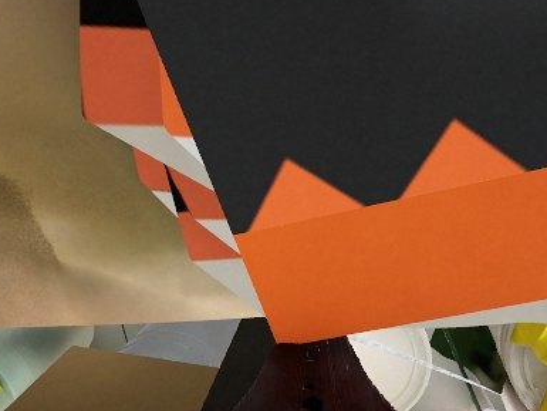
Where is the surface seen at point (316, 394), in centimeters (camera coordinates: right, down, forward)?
(0.6, 2.6, 6.0)

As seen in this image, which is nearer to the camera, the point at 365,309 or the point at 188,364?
the point at 365,309

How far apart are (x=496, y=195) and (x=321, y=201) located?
24mm

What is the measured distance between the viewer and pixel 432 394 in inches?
38.95

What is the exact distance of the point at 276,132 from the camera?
0.187 feet

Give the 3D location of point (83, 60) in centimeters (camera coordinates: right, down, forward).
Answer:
(-4.6, -3.5, 11.0)

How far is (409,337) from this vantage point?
31.93 inches

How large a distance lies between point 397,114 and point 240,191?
0.024 m

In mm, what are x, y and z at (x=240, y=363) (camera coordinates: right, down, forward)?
(-25, 124, 351)

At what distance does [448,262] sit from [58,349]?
1.296 m

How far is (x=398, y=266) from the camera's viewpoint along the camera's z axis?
6.5cm

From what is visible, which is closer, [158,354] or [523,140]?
[523,140]

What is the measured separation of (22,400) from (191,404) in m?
0.267

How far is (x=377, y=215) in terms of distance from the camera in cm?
6.1

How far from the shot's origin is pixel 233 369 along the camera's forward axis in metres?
0.346

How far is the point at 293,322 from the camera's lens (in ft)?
0.237

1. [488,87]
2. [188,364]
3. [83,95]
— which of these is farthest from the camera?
[188,364]

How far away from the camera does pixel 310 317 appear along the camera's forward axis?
72 mm

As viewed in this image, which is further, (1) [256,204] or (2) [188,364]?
(2) [188,364]

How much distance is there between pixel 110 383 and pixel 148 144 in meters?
0.807

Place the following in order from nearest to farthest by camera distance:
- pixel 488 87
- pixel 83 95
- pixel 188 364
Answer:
pixel 488 87 < pixel 83 95 < pixel 188 364

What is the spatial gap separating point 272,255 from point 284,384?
0.018 meters

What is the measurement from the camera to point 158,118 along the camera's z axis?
0.115 metres
